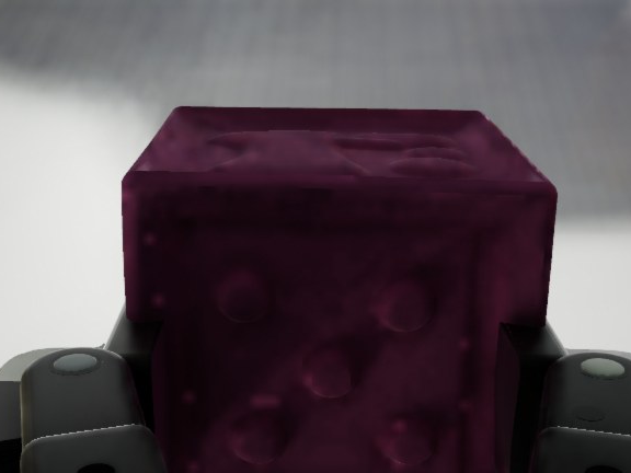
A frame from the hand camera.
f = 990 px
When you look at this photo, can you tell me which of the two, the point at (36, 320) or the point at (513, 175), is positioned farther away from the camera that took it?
point at (36, 320)
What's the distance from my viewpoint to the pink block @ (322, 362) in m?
0.129
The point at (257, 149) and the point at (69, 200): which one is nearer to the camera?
point at (257, 149)
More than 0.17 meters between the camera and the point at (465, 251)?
no
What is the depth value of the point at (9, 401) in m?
0.111
